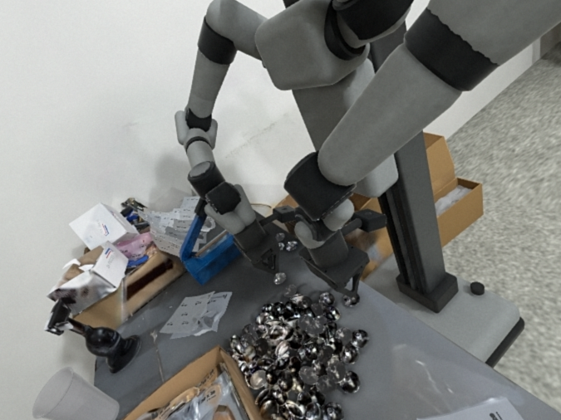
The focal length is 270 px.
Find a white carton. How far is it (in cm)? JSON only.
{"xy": [75, 282], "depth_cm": 66.2}
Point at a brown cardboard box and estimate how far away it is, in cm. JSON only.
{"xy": [169, 388], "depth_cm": 47.9}
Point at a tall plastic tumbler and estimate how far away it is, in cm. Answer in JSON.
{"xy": [56, 399], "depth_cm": 51.5}
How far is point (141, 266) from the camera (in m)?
0.758
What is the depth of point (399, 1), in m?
0.346
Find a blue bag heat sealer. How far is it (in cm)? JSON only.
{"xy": [218, 253], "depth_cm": 73.2}
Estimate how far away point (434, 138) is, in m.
1.392
